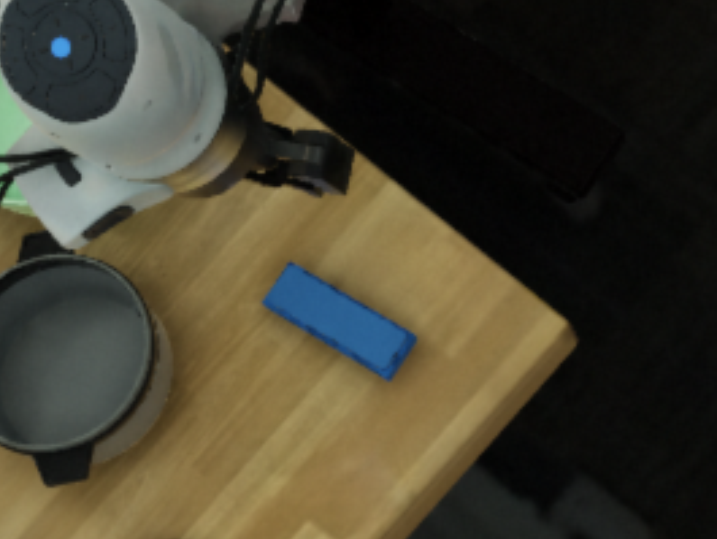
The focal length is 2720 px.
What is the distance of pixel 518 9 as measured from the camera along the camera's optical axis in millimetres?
2558

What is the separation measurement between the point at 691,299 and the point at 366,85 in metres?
0.378

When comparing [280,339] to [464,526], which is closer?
[280,339]

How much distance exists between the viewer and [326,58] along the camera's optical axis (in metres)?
2.585

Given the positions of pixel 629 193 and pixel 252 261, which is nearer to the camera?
pixel 252 261

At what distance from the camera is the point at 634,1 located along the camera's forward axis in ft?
8.318

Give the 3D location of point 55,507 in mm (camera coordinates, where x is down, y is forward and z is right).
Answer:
(147, 1679, -187)

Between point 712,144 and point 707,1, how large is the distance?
0.469 feet

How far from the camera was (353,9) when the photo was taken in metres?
2.431

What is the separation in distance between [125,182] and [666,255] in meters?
1.109

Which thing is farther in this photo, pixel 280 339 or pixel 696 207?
pixel 696 207

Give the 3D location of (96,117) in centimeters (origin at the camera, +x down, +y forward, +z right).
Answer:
(-7.2, 129.2, -12.5)

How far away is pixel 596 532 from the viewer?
2382 mm

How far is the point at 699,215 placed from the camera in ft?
8.053

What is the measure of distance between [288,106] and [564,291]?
2.535ft

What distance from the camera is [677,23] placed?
251.9cm

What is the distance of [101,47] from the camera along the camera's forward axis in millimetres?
1280

